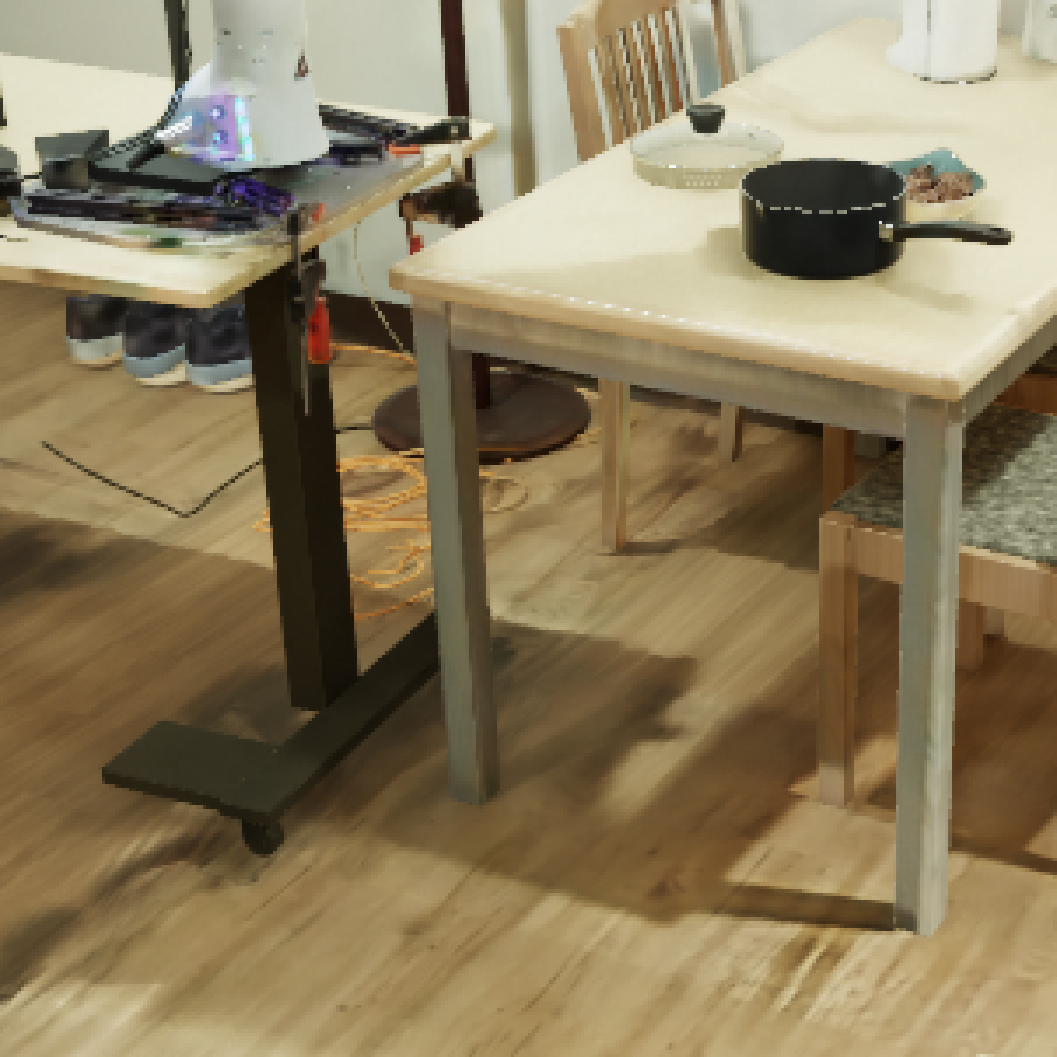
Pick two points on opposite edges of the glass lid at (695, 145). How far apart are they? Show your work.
Actual span ≈ 20.5 cm
Opposite edges: (630, 145), (784, 145)
Span in pixels = 784 − 630 = 154 px
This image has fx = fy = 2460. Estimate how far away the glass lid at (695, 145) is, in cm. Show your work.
Depth = focal length × actual span / span in pixels = 2460 × 20.5 / 154 = 327.5 cm
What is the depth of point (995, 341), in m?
2.787
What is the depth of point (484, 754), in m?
3.321
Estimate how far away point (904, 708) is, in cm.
294.5
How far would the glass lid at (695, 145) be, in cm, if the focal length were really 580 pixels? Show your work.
Depth = focal length × actual span / span in pixels = 580 × 20.5 / 154 = 77.2 cm
